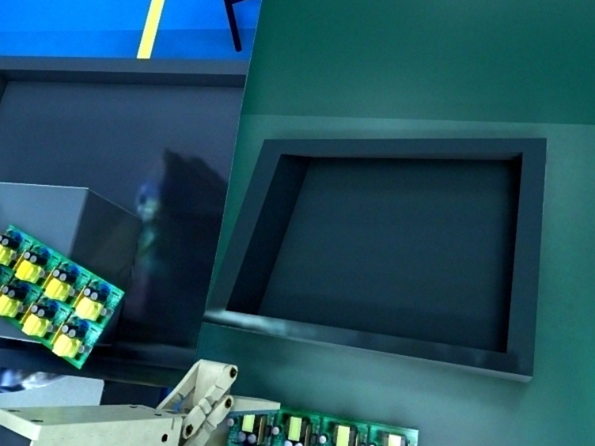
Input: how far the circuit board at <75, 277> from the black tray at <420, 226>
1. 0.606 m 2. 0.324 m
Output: 2
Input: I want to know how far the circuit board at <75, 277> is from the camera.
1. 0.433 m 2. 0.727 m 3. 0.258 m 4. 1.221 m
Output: 1
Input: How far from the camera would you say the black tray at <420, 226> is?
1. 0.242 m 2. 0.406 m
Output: 2
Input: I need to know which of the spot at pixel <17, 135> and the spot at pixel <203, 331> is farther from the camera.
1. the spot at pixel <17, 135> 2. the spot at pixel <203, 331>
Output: 1
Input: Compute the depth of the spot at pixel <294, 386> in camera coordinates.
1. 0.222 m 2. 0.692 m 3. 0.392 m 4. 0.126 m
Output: 3
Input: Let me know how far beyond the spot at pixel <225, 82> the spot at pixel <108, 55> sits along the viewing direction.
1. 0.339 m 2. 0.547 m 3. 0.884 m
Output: 3
